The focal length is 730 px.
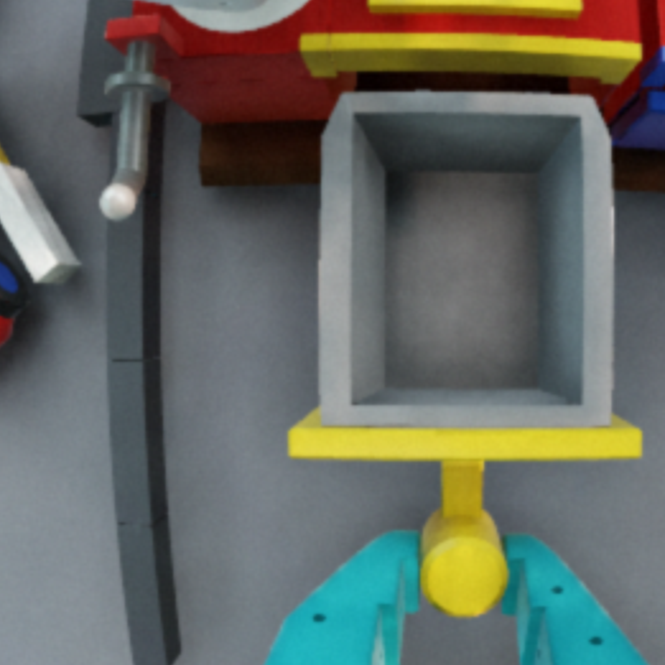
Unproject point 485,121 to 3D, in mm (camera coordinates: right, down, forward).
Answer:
(20, -28, 93)

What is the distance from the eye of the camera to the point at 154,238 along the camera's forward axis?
0.458ft

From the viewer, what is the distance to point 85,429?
14.7cm

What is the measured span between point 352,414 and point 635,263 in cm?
7.1

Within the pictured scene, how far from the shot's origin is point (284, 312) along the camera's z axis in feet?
0.46

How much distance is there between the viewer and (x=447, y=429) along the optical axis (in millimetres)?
91

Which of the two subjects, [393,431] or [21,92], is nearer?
[393,431]

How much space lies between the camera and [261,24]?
0.316 ft

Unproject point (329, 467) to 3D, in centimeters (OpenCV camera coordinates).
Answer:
(-0.1, 2.6, 14.0)

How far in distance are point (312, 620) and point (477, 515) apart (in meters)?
0.03

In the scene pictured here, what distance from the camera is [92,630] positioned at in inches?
5.85

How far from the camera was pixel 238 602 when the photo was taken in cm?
14.3

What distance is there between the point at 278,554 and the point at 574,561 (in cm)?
5.9

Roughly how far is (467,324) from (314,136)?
0.05m

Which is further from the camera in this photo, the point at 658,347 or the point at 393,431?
the point at 658,347

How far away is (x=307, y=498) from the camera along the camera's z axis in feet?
0.46
